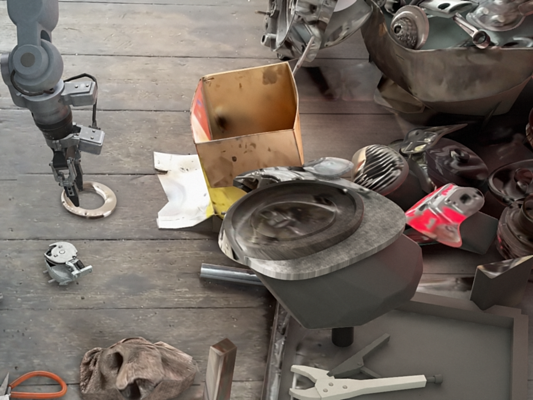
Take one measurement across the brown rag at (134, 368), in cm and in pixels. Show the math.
Physical size ≈ 19.8 cm
Edge pixels: (79, 368), (196, 368)
Size in pixels = 196 - 79 = 117 px
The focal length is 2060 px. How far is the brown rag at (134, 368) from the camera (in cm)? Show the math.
Distance from the camera = focal length * physical size / size in pixels = 2060 * 19.8 / 117 = 348.6 cm
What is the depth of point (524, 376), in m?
3.607
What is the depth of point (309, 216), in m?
3.448
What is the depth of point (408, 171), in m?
3.867
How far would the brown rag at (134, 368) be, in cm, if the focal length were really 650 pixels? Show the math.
Distance from the camera = focal length * physical size / size in pixels = 650 * 19.8 / 117 = 110.0 cm
